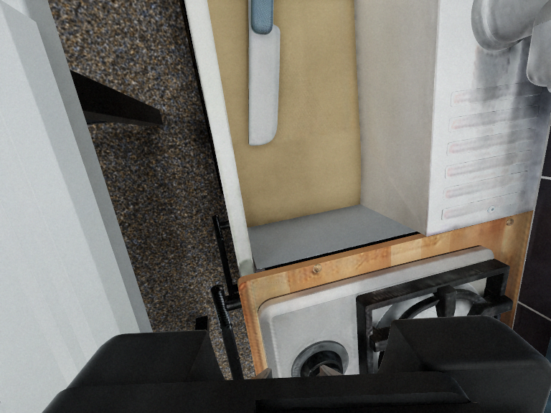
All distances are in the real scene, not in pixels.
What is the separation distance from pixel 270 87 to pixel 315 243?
0.502 feet

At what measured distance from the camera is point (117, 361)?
4.3 cm

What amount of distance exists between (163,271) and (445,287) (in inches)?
27.33

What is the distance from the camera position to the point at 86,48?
54.8 centimetres

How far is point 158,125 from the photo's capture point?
0.619 m

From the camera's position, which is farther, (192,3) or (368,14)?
(368,14)

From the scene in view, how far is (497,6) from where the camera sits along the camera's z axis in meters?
0.160

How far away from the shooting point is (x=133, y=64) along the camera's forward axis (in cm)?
57.4

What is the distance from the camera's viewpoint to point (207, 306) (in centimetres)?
77.9

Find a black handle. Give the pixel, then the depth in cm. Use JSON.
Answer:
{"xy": [226, 325], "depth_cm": 29.1}

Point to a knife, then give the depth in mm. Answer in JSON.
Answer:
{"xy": [262, 112], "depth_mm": 249}

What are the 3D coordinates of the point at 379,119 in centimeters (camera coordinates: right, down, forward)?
(10.0, -8.4, 24.7)

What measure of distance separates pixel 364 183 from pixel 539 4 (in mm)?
180

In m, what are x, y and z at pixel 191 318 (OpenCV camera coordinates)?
(-0.254, 0.341, 0.777)

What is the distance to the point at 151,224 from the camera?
676 mm

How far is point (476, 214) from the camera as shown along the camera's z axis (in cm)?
22.1

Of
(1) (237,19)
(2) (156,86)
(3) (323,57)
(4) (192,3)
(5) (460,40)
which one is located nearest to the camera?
(4) (192,3)

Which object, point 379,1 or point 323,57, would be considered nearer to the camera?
point 379,1

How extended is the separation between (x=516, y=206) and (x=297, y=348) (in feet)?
0.753
